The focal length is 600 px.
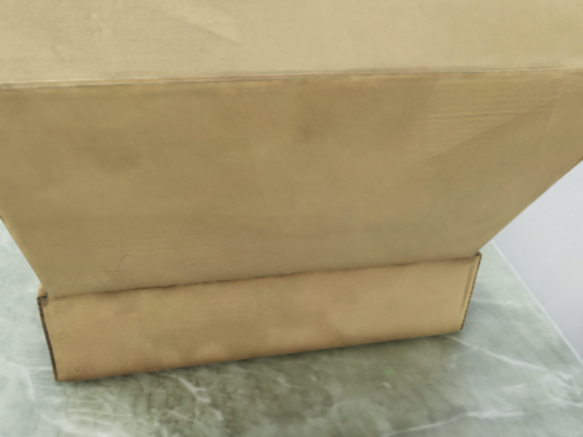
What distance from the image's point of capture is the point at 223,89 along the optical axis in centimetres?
18.4

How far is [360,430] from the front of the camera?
32.8 centimetres

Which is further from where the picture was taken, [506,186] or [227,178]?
[506,186]

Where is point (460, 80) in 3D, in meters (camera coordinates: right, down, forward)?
(0.057, -0.047, 0.201)

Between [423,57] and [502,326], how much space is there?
0.895 ft

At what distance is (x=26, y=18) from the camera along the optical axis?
0.174 meters

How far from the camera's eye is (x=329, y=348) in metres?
0.386

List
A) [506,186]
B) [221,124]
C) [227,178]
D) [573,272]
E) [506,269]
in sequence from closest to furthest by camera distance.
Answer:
[221,124]
[227,178]
[506,186]
[573,272]
[506,269]

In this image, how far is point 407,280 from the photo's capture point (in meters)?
0.373

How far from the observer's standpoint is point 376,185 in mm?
261

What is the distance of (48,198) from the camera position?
0.225m

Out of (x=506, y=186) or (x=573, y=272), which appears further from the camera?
(x=573, y=272)

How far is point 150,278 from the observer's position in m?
0.321

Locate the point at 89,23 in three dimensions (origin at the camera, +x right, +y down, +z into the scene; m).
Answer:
(-0.060, -0.058, 0.178)

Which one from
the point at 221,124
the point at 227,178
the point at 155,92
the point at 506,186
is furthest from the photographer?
the point at 506,186

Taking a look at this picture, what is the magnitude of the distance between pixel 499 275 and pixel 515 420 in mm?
153

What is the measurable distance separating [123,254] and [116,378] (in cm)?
10.7

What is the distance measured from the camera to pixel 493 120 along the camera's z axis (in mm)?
229

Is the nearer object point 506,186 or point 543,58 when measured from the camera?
point 543,58

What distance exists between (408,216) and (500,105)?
0.090 metres

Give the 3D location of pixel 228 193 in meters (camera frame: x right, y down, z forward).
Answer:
(-0.026, -0.010, 0.245)

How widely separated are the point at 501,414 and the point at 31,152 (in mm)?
286

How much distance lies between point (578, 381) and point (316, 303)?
169 millimetres
